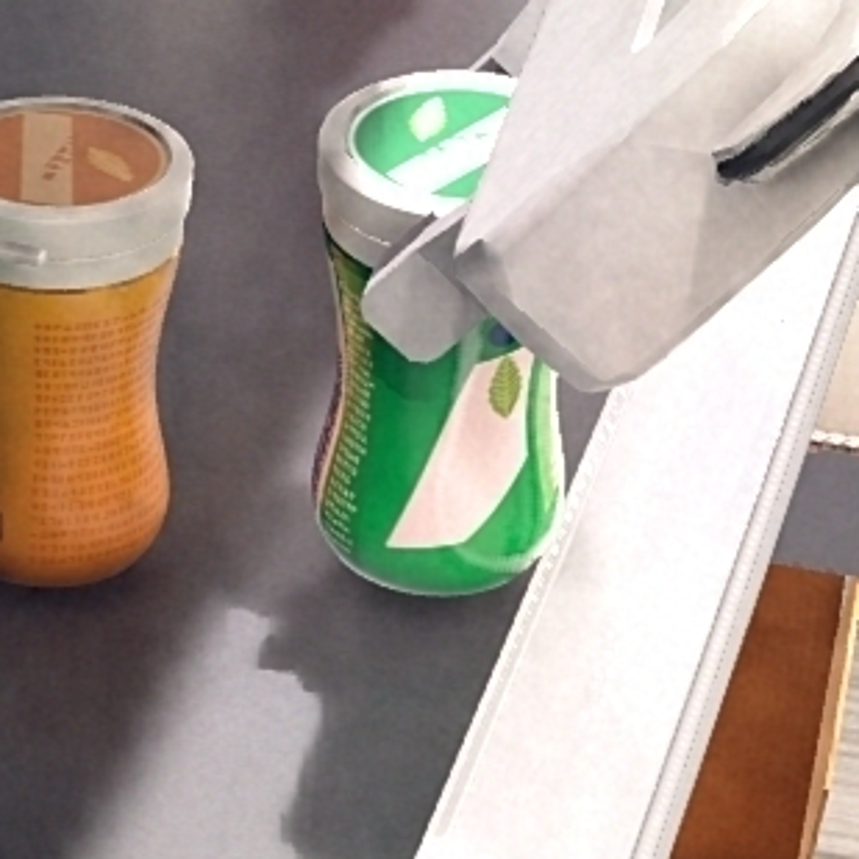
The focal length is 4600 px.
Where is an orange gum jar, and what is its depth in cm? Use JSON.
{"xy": [9, 262], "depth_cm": 84.8}
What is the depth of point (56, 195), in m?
0.849
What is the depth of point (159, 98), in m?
1.072
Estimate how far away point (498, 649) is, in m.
0.877
